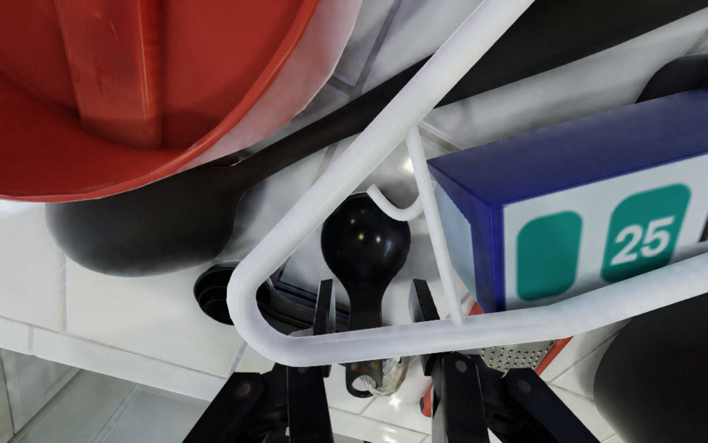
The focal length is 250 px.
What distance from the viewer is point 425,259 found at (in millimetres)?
141

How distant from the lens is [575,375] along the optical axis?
0.187 metres

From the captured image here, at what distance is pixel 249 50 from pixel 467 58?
2.39 inches

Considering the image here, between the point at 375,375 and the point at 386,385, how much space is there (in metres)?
0.015

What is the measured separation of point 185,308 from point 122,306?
0.040m

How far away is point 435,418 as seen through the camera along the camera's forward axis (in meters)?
0.085

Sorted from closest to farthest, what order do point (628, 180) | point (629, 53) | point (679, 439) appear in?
point (628, 180)
point (629, 53)
point (679, 439)

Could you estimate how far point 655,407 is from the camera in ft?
0.454

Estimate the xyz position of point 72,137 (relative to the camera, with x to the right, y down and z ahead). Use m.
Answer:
(-0.081, -0.024, 0.072)

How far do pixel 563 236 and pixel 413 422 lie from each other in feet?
0.762

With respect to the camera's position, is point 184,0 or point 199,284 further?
point 199,284

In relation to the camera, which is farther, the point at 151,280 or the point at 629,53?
the point at 151,280

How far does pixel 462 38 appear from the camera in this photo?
0.050 meters

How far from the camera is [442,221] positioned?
0.095 m

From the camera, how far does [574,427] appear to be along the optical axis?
0.071m

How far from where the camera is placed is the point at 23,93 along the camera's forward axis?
0.240 ft

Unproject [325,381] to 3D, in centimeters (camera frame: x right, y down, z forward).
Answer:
(-2.2, 12.1, 19.0)
